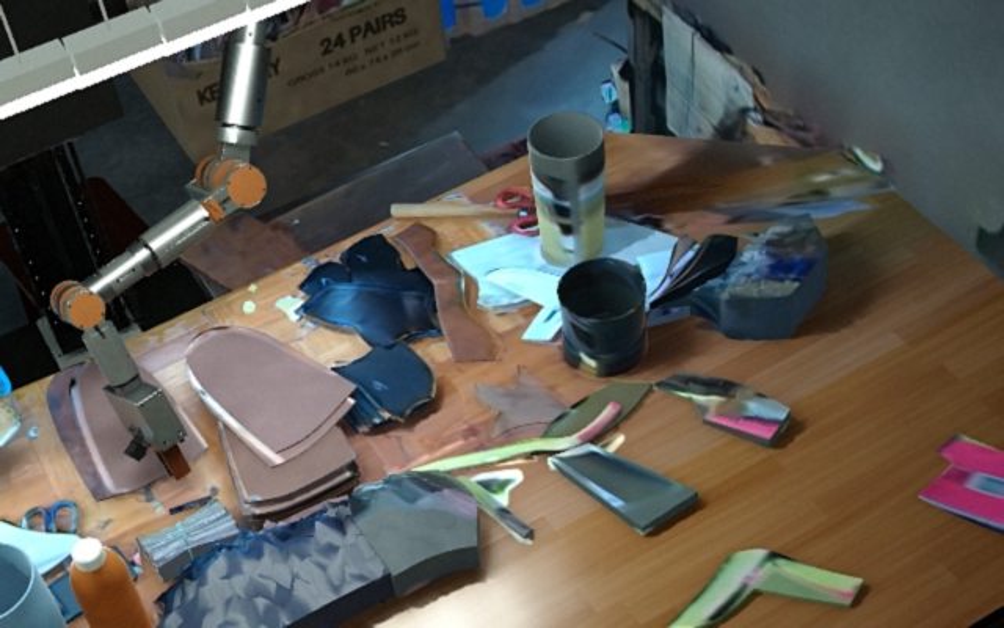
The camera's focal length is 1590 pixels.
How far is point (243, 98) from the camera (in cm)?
240.4
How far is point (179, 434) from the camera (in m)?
2.309
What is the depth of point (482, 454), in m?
2.371
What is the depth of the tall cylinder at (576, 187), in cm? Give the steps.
Physical size ≈ 11.5 cm
Edges: (533, 191), (605, 185)
Apparent size = √((605 - 533)² + (191 - 185)²) = 72 px
Depth = focal length · physical size / apparent size = 1590 · 11.5 / 72 = 254.0 cm
